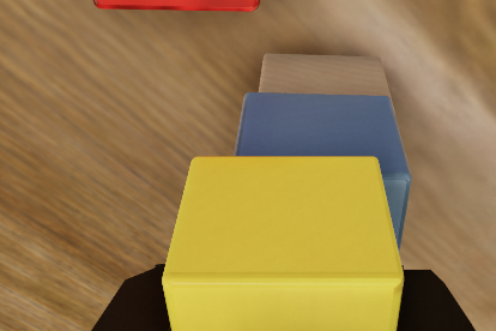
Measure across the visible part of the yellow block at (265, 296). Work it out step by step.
Actual size ≈ 2.9 cm
Endpoints: (164, 296), (401, 296)
Apparent size = 401 - 164 = 237 px
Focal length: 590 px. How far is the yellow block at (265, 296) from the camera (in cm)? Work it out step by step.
Depth = focal length * actual size / apparent size = 590 * 2.9 / 237 = 7.2 cm
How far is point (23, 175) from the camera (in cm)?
16.7
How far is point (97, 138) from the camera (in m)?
0.160
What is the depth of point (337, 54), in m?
0.147
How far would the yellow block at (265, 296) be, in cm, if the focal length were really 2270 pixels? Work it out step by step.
Depth = focal length * actual size / apparent size = 2270 * 2.9 / 237 = 27.8 cm
